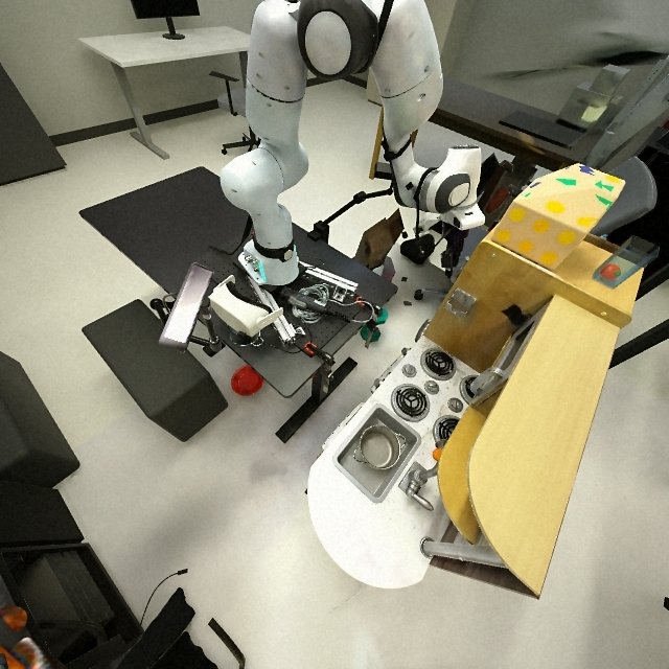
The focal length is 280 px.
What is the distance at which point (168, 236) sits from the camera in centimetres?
113.2

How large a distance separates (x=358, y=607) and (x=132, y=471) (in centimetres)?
110.6

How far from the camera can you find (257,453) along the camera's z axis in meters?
1.363

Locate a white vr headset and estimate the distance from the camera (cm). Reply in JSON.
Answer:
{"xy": [247, 315], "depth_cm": 76.1}

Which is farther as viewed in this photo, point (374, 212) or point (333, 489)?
point (374, 212)

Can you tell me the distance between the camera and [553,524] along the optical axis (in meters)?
0.429

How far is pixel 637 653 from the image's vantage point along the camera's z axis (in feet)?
3.542

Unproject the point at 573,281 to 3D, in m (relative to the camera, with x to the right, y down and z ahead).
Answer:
(0.611, -0.135, 0.724)

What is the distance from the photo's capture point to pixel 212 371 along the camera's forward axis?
1.580 meters

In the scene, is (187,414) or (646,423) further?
(646,423)

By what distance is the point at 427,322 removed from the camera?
1142 millimetres

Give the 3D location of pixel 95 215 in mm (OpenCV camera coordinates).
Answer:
(-984, -489, 1165)

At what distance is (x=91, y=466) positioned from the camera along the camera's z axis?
1.271 meters

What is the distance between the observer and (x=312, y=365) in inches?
33.98

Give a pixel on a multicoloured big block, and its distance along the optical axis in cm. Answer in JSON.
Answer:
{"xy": [540, 229], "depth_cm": 69.6}

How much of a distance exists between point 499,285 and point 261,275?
72.7 cm

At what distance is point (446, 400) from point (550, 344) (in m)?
0.425

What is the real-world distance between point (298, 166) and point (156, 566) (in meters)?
1.506

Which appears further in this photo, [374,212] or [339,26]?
[374,212]
